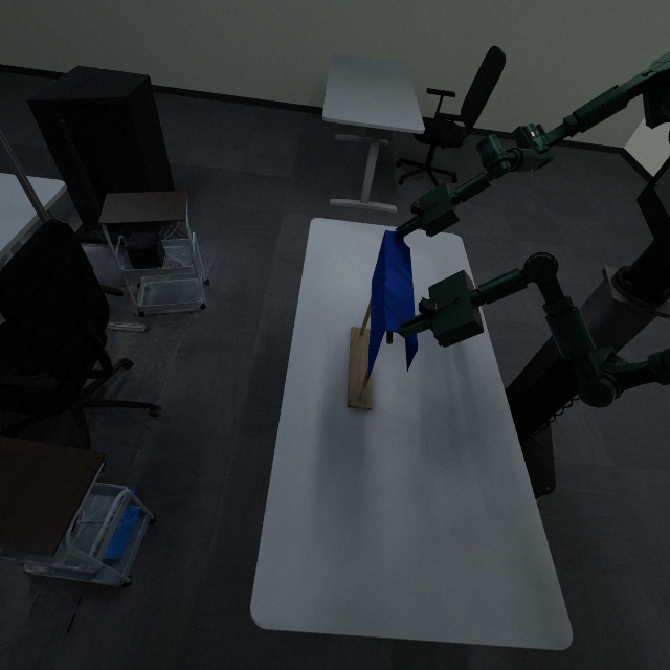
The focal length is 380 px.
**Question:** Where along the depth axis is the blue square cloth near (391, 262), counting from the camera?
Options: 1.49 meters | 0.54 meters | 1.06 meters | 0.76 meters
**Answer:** 1.06 meters

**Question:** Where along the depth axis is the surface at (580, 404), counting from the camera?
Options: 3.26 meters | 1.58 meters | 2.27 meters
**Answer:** 2.27 meters

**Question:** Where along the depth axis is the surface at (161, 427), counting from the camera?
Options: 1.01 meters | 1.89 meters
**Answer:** 1.89 meters

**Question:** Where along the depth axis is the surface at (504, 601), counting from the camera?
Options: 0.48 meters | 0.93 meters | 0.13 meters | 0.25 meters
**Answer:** 0.93 meters

